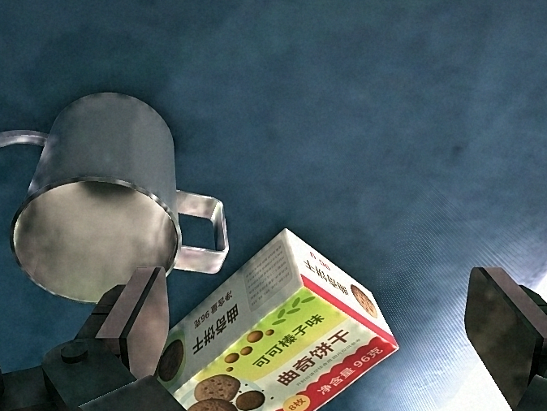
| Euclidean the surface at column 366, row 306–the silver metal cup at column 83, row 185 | 19.4 centimeters |
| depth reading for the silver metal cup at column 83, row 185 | 28.3 centimeters |
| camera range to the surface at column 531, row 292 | 13.2 centimeters |
